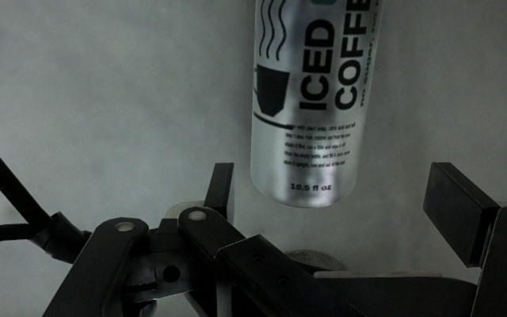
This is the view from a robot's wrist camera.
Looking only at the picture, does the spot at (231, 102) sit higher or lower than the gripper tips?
The spot at (231, 102) is higher in the picture.
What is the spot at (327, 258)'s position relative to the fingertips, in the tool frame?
2.6 centimetres right, 11.1 centimetres down and 9.2 centimetres forward in the gripper frame.
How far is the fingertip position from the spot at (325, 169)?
Distance is 2.5 centimetres.
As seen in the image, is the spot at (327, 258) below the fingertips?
Yes.
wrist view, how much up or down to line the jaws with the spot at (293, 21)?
5.9 centimetres up in the tool frame.
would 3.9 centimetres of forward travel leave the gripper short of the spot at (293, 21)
No.
